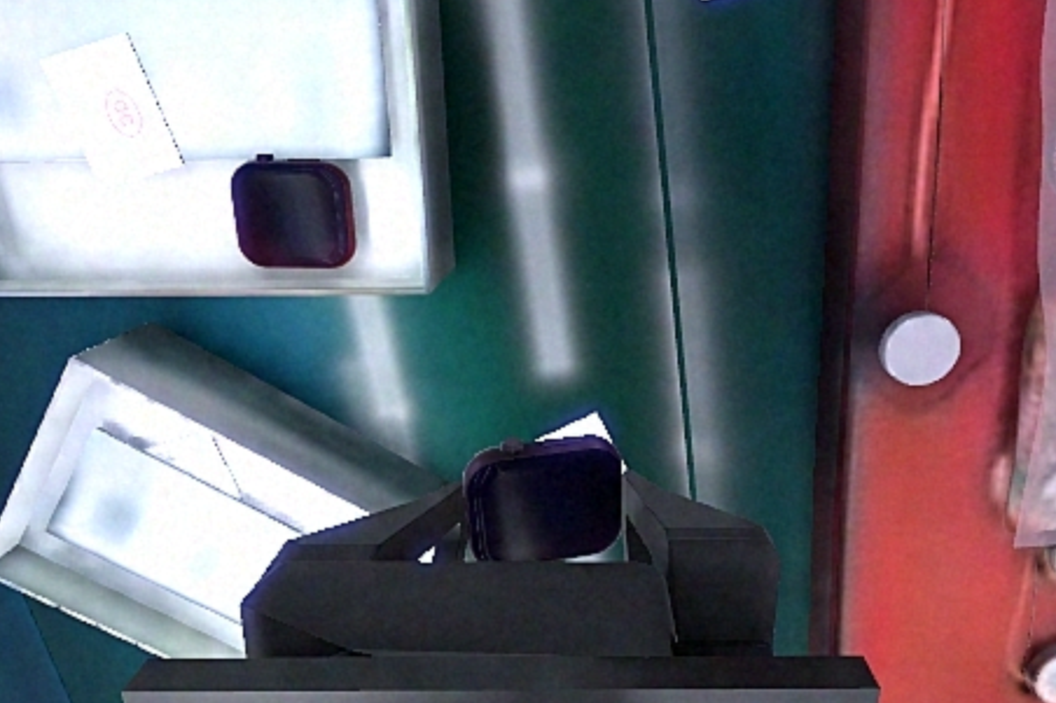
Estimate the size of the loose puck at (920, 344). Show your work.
Actual span ≈ 3.0 cm
Edge pixels: (902, 382), (936, 314)
Apparent span = sqrt((936 - 902)^2 + (382 - 314)^2) = 76 px
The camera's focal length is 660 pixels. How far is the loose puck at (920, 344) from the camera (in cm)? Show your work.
Depth = focal length * actual span / apparent span = 660 * 3.0 / 76 = 26.1 cm
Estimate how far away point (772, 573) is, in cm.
11.8
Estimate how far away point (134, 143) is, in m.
0.24
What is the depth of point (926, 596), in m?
0.30
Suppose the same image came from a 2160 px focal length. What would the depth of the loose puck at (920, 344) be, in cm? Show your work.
Depth = focal length * actual span / apparent span = 2160 * 3.0 / 76 = 85.3 cm
